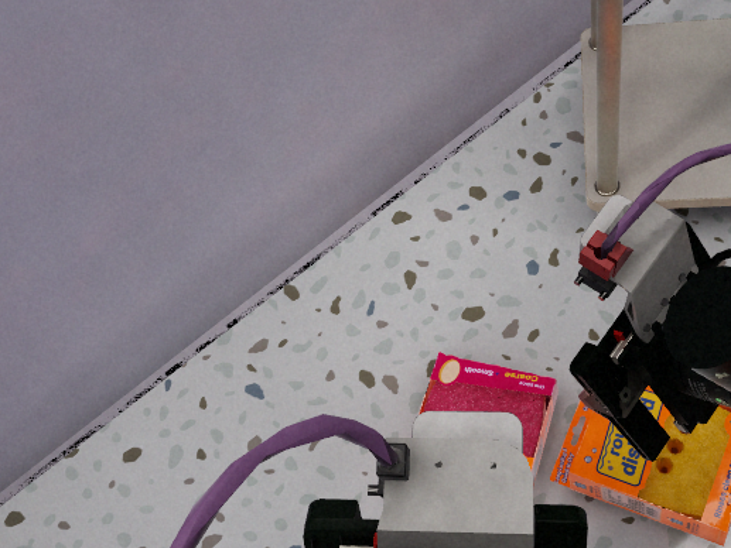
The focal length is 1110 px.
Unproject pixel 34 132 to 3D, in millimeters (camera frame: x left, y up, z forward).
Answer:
(238, 102, 804)

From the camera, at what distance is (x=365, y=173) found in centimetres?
110.6

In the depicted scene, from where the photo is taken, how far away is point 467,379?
0.943m

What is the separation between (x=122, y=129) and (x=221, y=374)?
0.278 m

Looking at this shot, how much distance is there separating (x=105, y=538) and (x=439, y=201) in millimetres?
438

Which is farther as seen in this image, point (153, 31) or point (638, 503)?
point (638, 503)

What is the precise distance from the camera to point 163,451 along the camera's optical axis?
1.011m

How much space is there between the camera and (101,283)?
963mm

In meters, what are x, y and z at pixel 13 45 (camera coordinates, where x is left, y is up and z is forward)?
(0.234, 0.152, 0.743)

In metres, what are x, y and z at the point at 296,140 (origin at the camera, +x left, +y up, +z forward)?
(0.062, 0.120, 1.002)

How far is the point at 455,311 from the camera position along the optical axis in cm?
102.2

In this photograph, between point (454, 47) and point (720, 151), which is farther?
point (454, 47)

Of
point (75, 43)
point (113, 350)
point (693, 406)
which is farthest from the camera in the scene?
point (113, 350)

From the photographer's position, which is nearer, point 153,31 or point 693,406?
point 693,406

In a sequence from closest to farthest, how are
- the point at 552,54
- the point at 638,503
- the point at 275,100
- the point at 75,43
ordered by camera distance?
1. the point at 75,43
2. the point at 638,503
3. the point at 275,100
4. the point at 552,54

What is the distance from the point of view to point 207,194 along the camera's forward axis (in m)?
0.973

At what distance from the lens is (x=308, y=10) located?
900 millimetres

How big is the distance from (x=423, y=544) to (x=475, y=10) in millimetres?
720

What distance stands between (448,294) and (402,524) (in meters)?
0.628

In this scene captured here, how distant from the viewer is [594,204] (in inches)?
38.32

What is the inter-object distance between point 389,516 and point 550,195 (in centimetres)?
69.0

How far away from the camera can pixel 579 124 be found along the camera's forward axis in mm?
1094

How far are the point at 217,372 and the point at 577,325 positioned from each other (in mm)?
334
